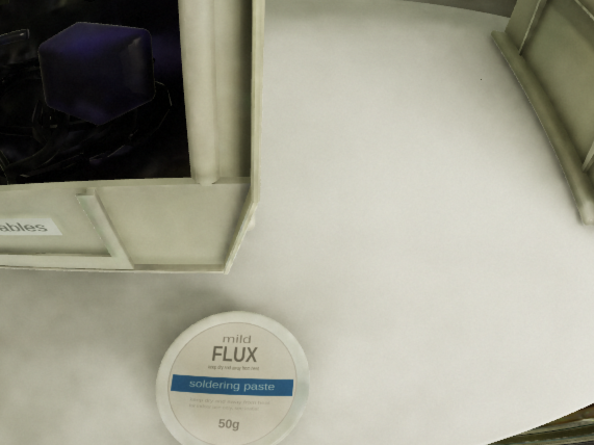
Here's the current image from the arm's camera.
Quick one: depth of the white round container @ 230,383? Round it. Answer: The camera depth at the white round container @ 230,383 is 5 inches.
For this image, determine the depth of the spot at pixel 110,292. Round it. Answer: The spot at pixel 110,292 has a depth from the camera of 7 inches.
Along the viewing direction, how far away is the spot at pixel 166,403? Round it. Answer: Measured from the camera, the spot at pixel 166,403 is 5 inches away.
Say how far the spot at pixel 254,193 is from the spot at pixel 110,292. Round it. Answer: The vector from the spot at pixel 254,193 to the spot at pixel 110,292 has a length of 5 inches.
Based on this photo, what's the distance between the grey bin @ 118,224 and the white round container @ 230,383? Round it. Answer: The straight-line distance between the grey bin @ 118,224 and the white round container @ 230,383 is 3 inches.
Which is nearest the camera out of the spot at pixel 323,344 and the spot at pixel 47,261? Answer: Of the spot at pixel 323,344 and the spot at pixel 47,261, the one in front from the camera's view is the spot at pixel 47,261.
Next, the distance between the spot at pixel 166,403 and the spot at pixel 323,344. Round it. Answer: The distance separating the spot at pixel 166,403 and the spot at pixel 323,344 is roughly 3 inches.
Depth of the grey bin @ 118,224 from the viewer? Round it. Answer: The grey bin @ 118,224 sits 5 inches from the camera.
